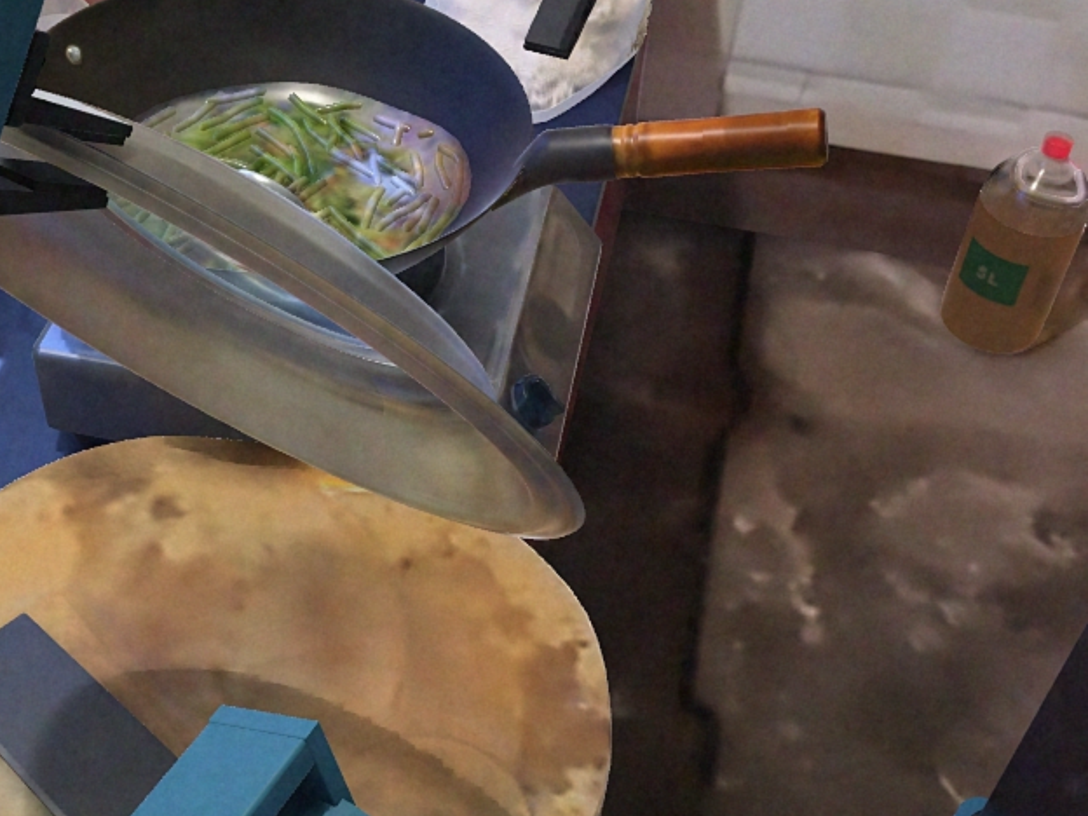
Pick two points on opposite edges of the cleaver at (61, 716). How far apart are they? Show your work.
Physical size ≈ 6.9 cm
Opposite edges: (10, 768), (97, 681)
Apparent size = √((97 − 10)² + (768 − 681)²) = 123 px
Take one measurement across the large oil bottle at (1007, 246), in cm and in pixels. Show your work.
Physical size ≈ 15.6 cm
Opposite edges: (965, 230), (1066, 270)
Apparent size = √((1066 − 965)² + (270 − 230)²) = 109 px
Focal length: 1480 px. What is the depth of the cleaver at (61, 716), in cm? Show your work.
Distance = focal length × physical size ÷ apparent size = 1480 × 6.9 ÷ 123 = 83.0 cm
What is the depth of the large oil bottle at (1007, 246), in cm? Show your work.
Distance = focal length × physical size ÷ apparent size = 1480 × 15.6 ÷ 109 = 211.8 cm
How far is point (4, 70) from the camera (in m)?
0.379
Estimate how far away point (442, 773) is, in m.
0.841
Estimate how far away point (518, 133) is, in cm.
104.6
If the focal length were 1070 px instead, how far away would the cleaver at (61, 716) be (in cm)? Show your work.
Distance = focal length × physical size ÷ apparent size = 1070 × 6.9 ÷ 123 = 60.0 cm
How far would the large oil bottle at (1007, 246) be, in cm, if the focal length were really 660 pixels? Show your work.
Distance = focal length × physical size ÷ apparent size = 660 × 15.6 ÷ 109 = 94.5 cm
